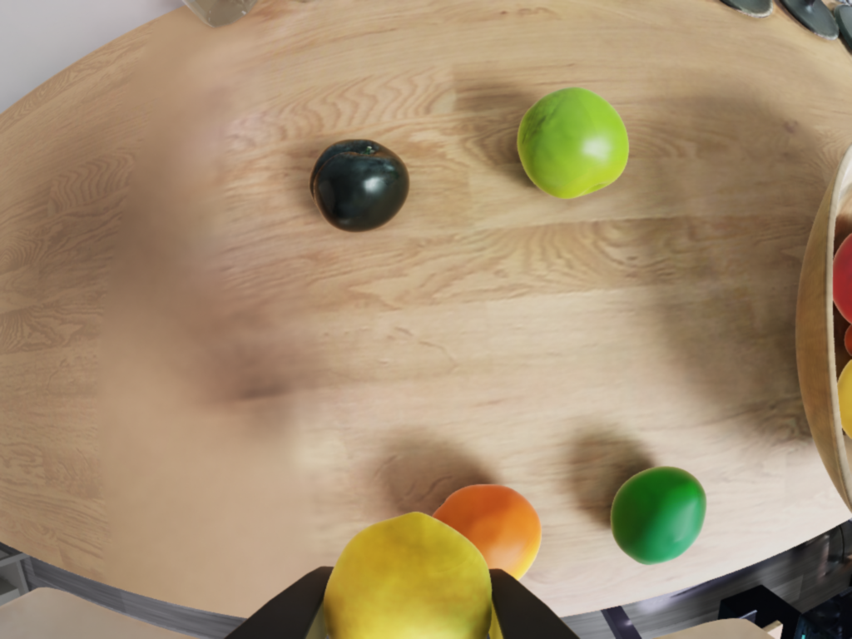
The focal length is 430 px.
Distance between end-effector fingertips and the dark round fruit at x=359, y=196?
0.218 metres
Should the hand be moved left or right to match up with the bright green fruit at x=554, y=149?
right
Should the arm shift up or down, in the image from its camera, to be aimed at the bright green fruit at x=554, y=149?
up
How far forward, along the gripper's axis, is the green lime at x=648, y=529 from the tips of the jaws?
0.052 metres
Horizontal alignment with the green lime at x=648, y=529 requires moving which way, left or right?
right
What's the approach-axis offset to the bright green fruit at x=554, y=149 from the fingertips?
0.052 metres
